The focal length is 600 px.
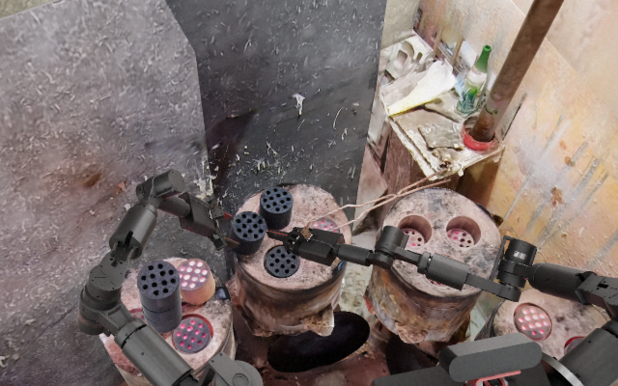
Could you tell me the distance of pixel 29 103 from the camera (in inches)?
50.81

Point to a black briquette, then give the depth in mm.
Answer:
(244, 226), 1730 mm

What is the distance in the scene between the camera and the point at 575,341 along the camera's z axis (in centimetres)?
168.6

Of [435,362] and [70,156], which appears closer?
[70,156]

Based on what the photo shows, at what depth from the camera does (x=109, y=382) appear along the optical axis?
2.32 meters

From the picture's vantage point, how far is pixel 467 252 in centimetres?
182.9

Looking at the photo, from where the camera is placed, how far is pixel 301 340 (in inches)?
90.55

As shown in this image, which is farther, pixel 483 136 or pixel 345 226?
pixel 483 136

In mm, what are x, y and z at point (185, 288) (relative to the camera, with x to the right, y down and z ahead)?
(-332, 256, 1611)

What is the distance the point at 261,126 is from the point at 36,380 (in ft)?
3.78

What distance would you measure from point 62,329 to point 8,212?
1.946ft

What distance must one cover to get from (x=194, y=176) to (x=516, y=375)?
1073 millimetres

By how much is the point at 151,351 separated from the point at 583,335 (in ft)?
4.07

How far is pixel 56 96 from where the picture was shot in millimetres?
1318

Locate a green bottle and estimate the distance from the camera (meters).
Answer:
[471, 93], 2.032 meters

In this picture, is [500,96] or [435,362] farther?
[435,362]

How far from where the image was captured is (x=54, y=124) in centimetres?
136.4

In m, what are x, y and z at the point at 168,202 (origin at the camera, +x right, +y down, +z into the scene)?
(-0.343, 0.022, 1.459)

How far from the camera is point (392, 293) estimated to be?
6.160ft
